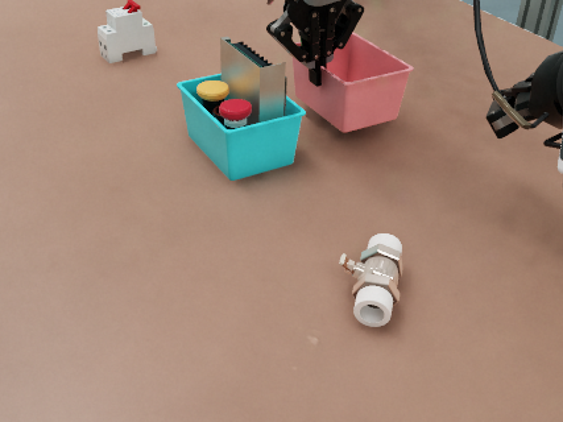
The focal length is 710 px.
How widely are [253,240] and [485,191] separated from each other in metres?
0.297

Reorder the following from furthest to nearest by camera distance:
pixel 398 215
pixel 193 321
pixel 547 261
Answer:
1. pixel 398 215
2. pixel 547 261
3. pixel 193 321

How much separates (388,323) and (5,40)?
0.856 meters

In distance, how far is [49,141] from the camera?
91.6 centimetres

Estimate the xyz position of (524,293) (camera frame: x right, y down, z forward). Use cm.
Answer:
(24.3, 8.3, 70.5)

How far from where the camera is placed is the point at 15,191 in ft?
2.695

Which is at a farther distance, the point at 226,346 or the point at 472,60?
the point at 472,60

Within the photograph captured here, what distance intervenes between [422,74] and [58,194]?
0.602m

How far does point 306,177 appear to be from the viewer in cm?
86.6

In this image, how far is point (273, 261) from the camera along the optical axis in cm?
73.3

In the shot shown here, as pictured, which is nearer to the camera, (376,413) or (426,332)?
(376,413)

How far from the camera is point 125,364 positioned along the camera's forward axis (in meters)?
0.614

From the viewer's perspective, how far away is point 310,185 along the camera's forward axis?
852 mm

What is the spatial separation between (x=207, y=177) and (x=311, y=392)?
347 millimetres

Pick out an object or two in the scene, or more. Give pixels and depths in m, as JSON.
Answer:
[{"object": "pipe fitting", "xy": [383, 282], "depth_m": 0.652}, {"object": "white circuit breaker", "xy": [139, 36], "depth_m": 1.121}, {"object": "blue box", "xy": [272, 136], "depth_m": 0.841}]

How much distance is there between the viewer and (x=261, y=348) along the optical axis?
63.4 centimetres

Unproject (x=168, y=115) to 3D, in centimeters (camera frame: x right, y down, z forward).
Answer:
(-15.8, -13.3, 98.4)

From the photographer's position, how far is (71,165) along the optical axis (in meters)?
0.871
